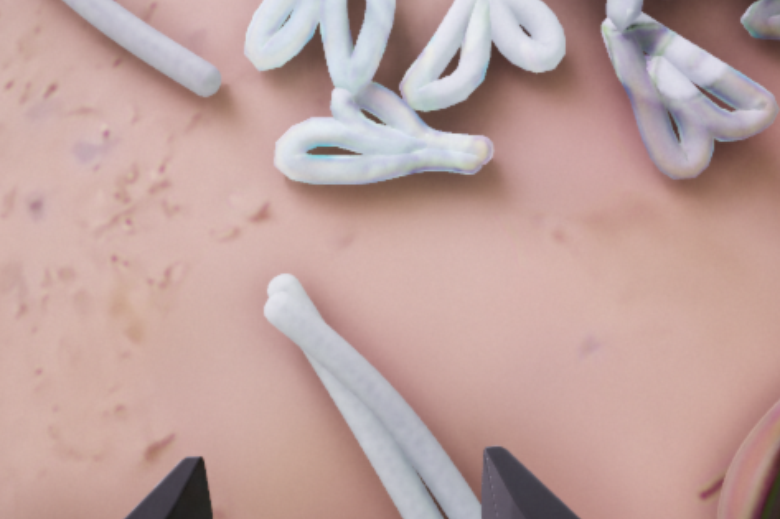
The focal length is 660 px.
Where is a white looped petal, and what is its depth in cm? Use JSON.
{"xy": [388, 140], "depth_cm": 14.1}
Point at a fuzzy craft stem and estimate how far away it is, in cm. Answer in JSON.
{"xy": [112, 17], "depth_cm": 14.5}
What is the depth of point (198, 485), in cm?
9.9
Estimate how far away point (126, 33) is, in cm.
14.5
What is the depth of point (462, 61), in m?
0.144
